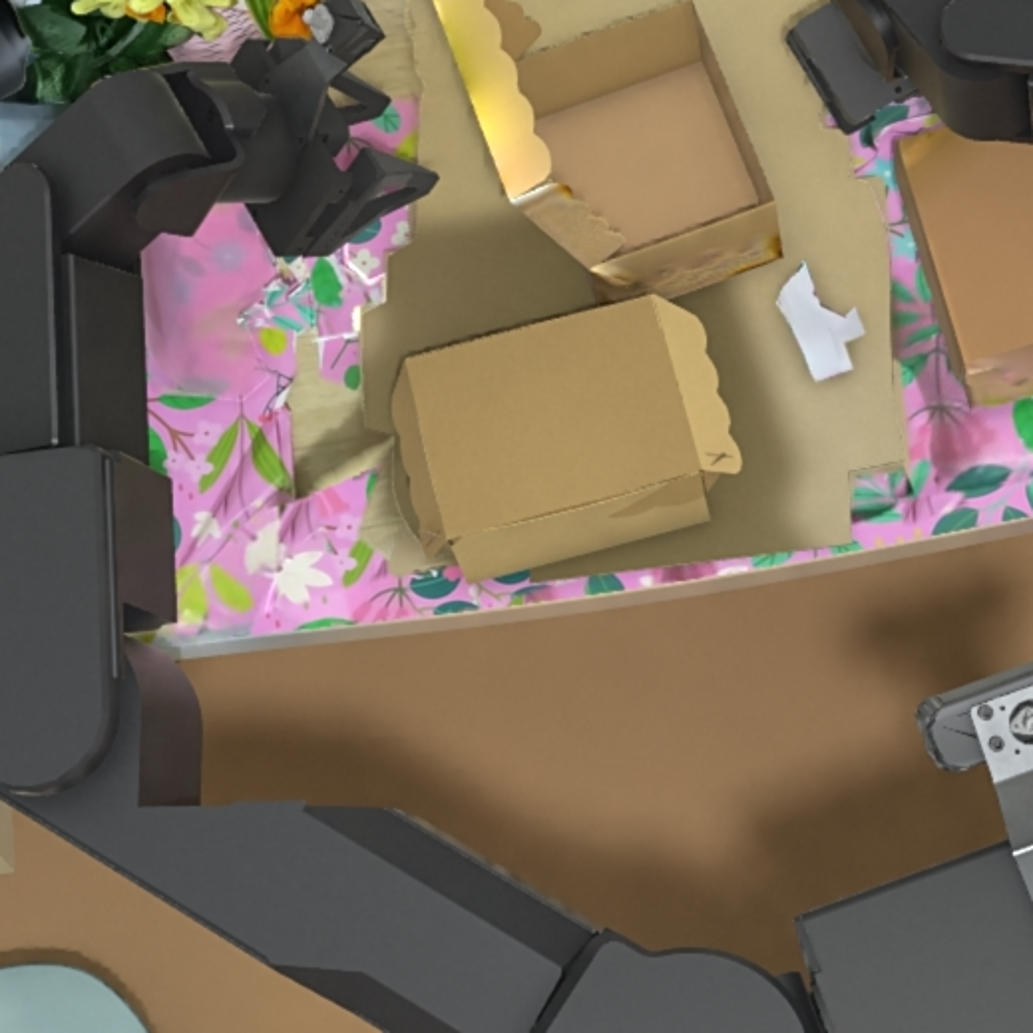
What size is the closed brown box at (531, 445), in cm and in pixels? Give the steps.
Real size ≈ 17.5 cm
Opposite edges: (410, 478), (719, 396)
Size in pixels = √((719 − 410)² + (478 − 396)²) = 320 px
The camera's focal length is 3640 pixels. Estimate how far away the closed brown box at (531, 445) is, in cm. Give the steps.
Distance = focal length × real size ÷ size in pixels = 3640 × 17.5 ÷ 320 = 199.1 cm
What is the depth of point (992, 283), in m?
1.979
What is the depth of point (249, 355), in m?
2.094
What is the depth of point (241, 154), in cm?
183.8
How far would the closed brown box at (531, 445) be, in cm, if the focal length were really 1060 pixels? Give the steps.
Distance = focal length × real size ÷ size in pixels = 1060 × 17.5 ÷ 320 = 58.0 cm
